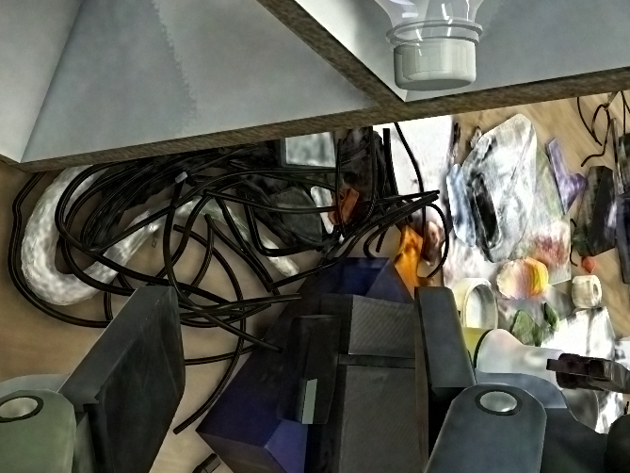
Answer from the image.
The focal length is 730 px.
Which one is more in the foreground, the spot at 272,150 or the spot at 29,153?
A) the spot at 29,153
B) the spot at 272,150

A

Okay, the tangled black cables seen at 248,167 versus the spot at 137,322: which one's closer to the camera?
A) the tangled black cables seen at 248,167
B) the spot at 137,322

B

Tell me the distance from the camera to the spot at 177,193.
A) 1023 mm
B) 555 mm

B

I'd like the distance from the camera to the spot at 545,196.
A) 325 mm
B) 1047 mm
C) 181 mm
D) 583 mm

B

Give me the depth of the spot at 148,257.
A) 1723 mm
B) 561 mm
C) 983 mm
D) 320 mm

B

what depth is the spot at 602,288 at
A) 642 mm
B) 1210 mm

B

